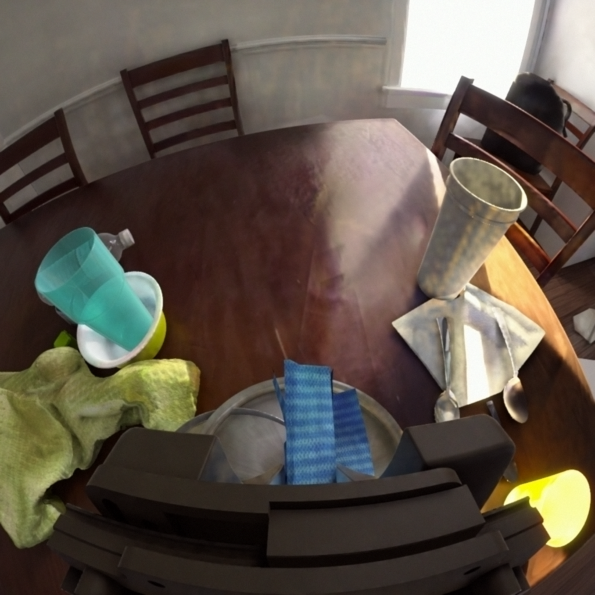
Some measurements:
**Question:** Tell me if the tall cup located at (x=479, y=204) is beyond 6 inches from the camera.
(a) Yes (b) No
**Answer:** a

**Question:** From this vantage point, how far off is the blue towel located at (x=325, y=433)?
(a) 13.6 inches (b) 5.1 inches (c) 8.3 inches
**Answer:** b

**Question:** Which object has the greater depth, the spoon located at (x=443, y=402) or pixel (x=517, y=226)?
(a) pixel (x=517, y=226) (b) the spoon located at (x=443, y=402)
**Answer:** a

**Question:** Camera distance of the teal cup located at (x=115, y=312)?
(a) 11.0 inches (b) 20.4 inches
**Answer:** a

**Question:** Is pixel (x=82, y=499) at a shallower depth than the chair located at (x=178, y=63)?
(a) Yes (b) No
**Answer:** a

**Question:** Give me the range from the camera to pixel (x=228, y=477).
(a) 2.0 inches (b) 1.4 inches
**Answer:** a

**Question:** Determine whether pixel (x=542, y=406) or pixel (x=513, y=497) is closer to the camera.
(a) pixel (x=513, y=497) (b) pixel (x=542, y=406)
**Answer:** a

